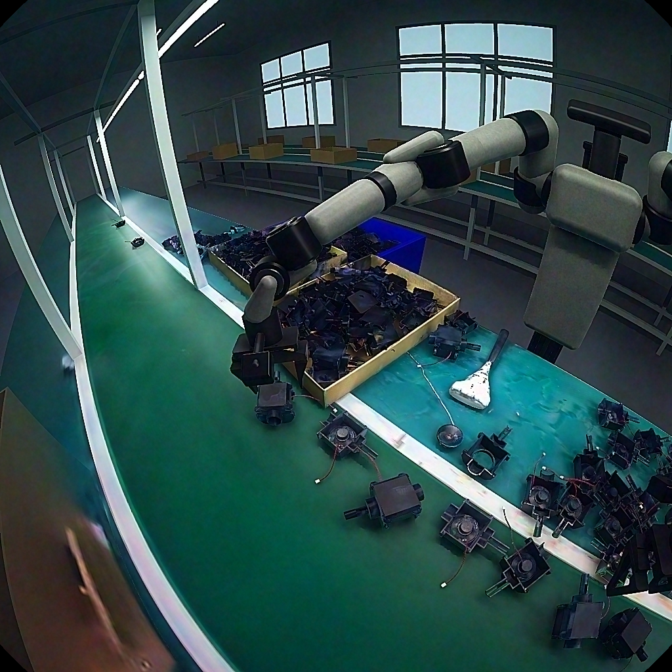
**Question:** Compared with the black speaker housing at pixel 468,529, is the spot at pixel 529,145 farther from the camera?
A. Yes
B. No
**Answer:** A. Yes

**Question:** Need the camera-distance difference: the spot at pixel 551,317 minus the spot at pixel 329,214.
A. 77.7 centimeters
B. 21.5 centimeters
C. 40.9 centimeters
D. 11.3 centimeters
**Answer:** B. 21.5 centimeters

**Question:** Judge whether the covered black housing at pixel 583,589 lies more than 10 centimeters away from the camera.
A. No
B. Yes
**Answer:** B. Yes

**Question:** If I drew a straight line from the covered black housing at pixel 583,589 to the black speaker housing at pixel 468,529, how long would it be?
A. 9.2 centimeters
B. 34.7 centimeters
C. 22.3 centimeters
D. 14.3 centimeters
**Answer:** C. 22.3 centimeters

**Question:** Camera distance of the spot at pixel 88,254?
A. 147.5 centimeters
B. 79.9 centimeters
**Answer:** A. 147.5 centimeters

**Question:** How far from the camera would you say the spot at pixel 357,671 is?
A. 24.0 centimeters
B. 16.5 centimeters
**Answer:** A. 24.0 centimeters

